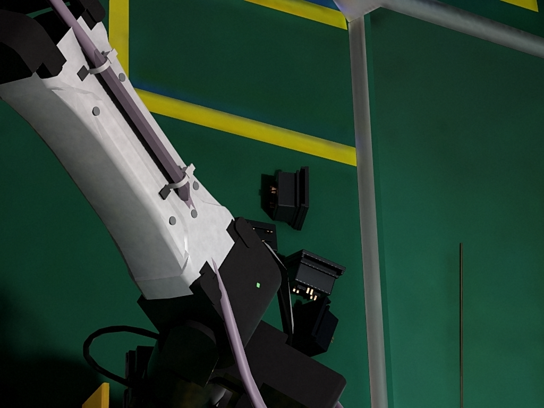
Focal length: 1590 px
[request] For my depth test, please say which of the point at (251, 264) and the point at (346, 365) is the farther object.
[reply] point at (346, 365)
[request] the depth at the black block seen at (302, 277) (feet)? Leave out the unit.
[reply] 4.7
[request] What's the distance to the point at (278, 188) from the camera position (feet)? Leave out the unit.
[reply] 4.8
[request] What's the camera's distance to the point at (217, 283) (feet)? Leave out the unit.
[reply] 3.2
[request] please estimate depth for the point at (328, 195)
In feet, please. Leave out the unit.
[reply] 5.0
